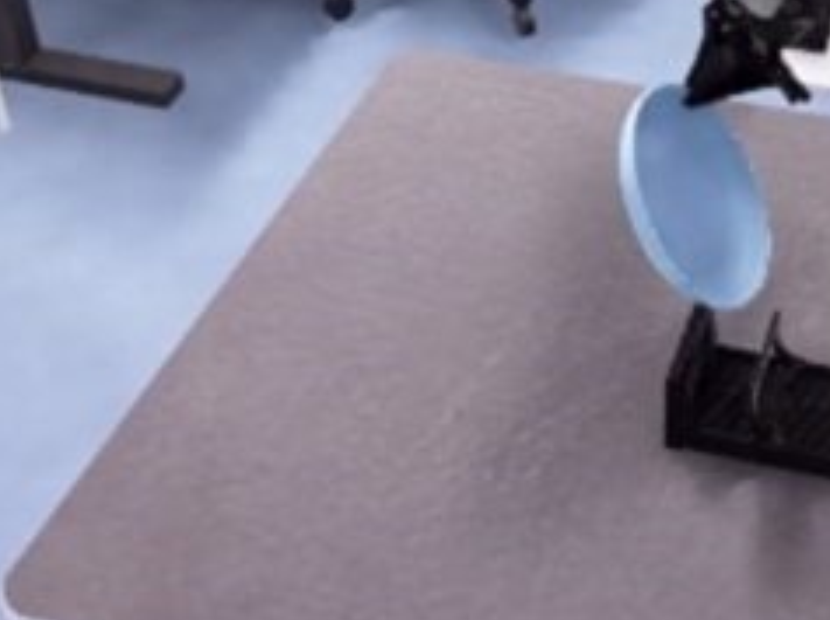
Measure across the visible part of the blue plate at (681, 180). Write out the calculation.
Physical size: about 19.8 cm
Edge pixels: (656, 84), (730, 307)
Apparent size = sqrt((730 - 656)^2 + (307 - 84)^2) = 235 px
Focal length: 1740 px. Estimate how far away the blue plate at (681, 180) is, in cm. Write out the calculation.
Distance from the camera = focal length * physical size / apparent size = 1740 * 19.8 / 235 = 146.6 cm
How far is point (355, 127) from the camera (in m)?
1.83
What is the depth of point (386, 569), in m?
1.38
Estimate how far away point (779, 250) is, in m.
1.67
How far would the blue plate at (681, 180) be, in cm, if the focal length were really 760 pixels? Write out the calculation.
Distance from the camera = focal length * physical size / apparent size = 760 * 19.8 / 235 = 64.0 cm
